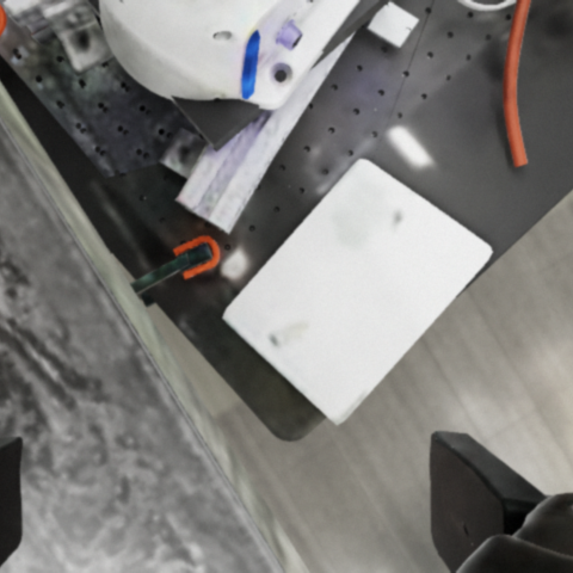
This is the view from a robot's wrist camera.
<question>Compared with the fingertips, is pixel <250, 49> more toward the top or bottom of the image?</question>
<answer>top</answer>
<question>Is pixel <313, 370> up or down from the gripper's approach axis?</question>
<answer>down</answer>
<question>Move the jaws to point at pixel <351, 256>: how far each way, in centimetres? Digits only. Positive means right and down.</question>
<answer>[7.5, -6.6]</answer>
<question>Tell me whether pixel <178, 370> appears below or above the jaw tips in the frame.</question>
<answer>above</answer>
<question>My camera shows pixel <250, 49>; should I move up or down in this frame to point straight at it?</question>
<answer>up</answer>
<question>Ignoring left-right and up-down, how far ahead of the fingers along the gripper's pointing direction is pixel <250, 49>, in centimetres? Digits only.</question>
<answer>21.1</answer>
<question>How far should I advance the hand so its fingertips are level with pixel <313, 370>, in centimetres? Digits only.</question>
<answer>36.3</answer>
